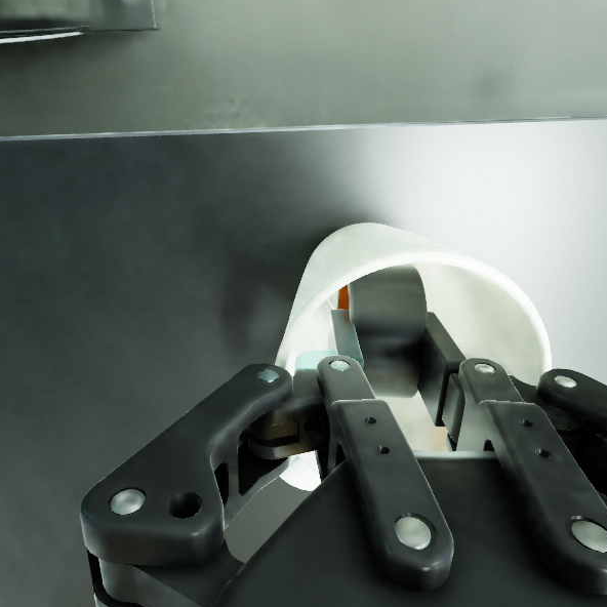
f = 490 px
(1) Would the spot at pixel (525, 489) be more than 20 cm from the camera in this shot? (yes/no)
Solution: No.
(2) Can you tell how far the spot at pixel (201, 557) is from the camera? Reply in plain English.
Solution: I'd say 7.9 cm.
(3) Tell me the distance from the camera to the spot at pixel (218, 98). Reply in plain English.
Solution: It's about 89.0 cm away.
